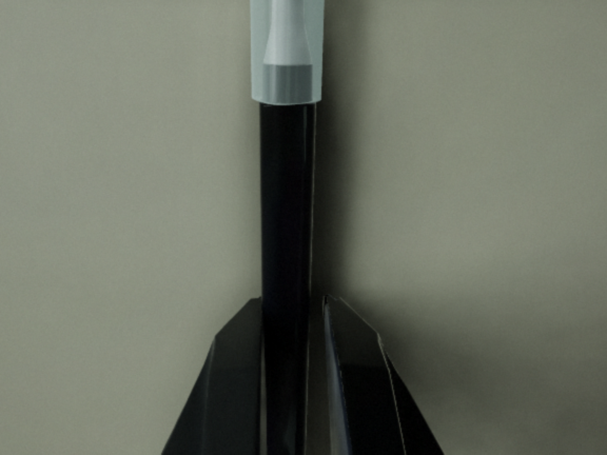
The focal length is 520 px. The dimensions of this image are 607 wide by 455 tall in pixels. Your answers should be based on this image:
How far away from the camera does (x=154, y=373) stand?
118mm

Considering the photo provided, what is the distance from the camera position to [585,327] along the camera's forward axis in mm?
117

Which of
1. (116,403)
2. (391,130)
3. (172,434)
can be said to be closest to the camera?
(172,434)

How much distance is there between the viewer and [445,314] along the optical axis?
0.12 metres

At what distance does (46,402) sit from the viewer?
120 millimetres

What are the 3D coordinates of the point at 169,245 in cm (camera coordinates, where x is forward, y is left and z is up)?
(10.5, 2.8, -0.4)

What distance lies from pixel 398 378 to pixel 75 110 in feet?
0.24

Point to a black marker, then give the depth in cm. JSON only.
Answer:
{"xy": [284, 251], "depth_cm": 9.4}

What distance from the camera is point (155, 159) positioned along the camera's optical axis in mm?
98

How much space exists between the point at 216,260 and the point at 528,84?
6.8 cm

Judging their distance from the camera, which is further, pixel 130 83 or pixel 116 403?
pixel 116 403

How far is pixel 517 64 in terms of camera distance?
94 millimetres

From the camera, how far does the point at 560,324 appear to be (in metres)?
0.12

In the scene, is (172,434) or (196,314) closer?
(172,434)

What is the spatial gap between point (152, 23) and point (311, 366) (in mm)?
79

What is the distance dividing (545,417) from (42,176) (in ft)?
0.41

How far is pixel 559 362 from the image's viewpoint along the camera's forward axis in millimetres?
121

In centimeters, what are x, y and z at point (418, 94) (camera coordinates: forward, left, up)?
(9.5, -2.1, 2.4)
